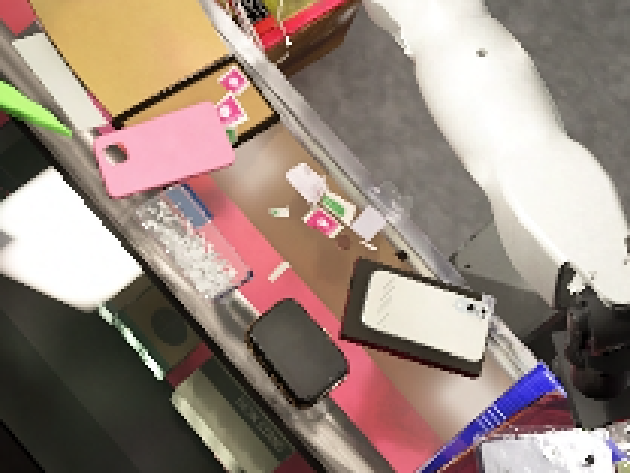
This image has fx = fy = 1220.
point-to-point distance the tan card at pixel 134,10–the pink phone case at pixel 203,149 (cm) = 19
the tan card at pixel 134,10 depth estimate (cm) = 146
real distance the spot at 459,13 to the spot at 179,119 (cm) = 39
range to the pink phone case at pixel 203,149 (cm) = 141
